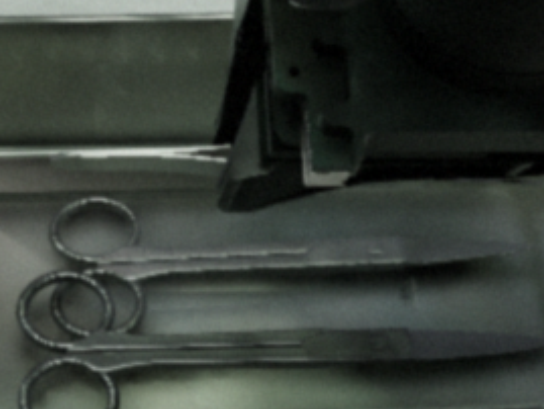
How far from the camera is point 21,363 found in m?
0.551

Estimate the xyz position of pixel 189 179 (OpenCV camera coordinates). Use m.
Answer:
(-0.025, -0.008, 0.609)

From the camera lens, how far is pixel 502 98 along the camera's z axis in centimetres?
44.7

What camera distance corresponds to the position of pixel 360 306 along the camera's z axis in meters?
0.571

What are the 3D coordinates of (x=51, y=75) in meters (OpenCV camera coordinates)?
(-0.065, -0.038, 0.603)

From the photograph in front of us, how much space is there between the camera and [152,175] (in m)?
0.610

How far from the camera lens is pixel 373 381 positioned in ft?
1.811

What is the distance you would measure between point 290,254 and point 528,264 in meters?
0.070

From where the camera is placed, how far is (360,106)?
1.449 ft

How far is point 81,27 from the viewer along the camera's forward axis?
0.594 meters

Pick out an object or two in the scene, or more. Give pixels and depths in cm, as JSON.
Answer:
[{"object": "metal scissors", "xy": [328, 347], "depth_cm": 55.2}]

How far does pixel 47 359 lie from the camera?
0.552m
